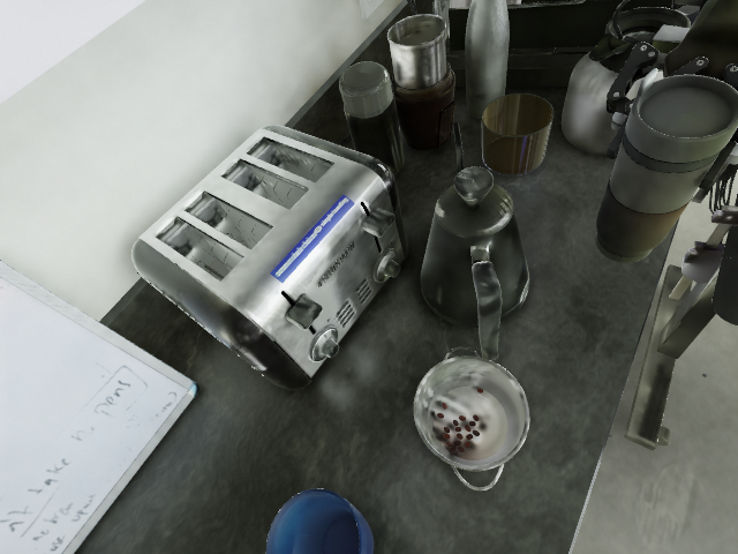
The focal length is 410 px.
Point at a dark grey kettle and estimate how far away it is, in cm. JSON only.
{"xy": [480, 271], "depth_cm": 43.4}
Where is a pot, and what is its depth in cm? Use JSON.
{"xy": [501, 410], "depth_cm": 48.8}
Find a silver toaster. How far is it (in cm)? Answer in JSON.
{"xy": [333, 234], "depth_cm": 46.4}
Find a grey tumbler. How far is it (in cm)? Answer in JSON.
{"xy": [633, 193], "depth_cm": 39.3}
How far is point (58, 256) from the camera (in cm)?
49.1
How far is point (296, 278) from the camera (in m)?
0.442
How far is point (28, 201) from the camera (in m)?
0.447
